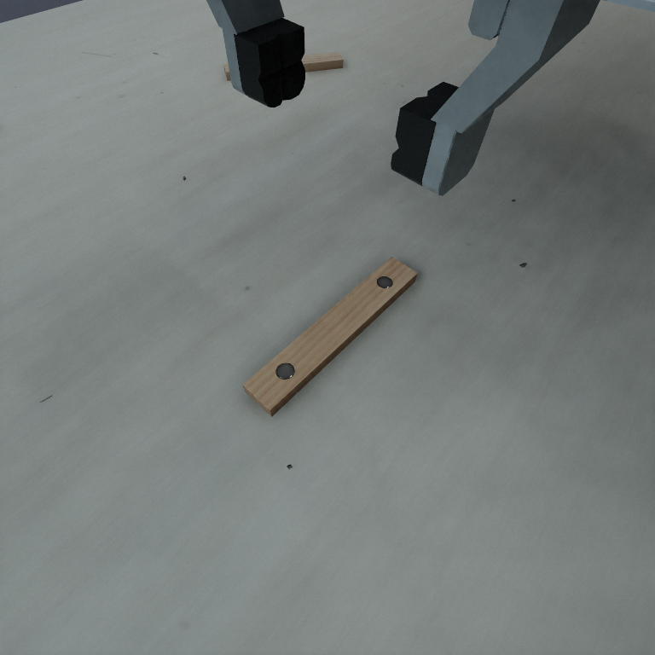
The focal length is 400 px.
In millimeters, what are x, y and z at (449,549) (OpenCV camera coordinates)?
(43, 79, 144)

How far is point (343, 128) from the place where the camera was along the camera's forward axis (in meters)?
0.308

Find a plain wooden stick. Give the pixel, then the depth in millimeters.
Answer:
[316,61], 359 millimeters

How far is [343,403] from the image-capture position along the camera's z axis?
17.6cm

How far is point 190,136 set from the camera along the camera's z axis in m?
0.299

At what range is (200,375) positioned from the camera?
183mm

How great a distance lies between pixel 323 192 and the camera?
262mm

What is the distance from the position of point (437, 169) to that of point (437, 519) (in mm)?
123

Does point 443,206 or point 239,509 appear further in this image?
point 443,206

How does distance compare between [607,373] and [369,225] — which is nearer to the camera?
[607,373]

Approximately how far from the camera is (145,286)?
0.699 feet

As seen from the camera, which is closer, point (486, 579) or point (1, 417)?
point (486, 579)

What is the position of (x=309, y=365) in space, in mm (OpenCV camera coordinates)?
(-8, 17, 178)

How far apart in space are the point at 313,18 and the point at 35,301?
42.3cm

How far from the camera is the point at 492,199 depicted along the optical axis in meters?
0.260

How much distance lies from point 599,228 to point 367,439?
0.656 feet

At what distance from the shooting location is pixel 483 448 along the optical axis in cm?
16.5

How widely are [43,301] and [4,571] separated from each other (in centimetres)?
12.4
